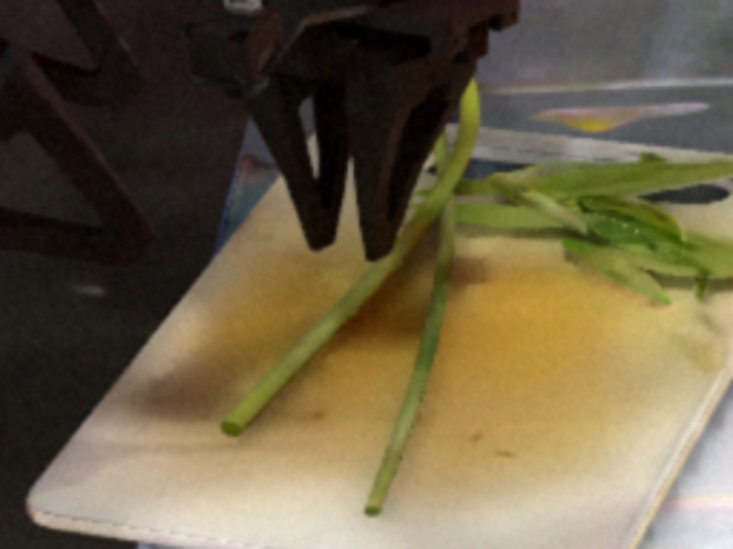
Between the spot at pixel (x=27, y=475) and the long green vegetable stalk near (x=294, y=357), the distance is 162 centimeters.
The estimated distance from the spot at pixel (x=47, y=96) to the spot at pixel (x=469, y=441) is 32 centimeters.
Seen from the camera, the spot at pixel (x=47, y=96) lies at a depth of 126 centimeters.
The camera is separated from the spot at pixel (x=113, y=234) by 129 centimeters.
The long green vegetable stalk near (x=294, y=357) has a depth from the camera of 157 centimeters.
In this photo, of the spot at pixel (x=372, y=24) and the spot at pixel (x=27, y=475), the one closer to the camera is the spot at pixel (x=372, y=24).
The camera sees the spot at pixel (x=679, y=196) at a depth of 169 centimeters.
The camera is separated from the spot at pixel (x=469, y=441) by 152 centimeters.
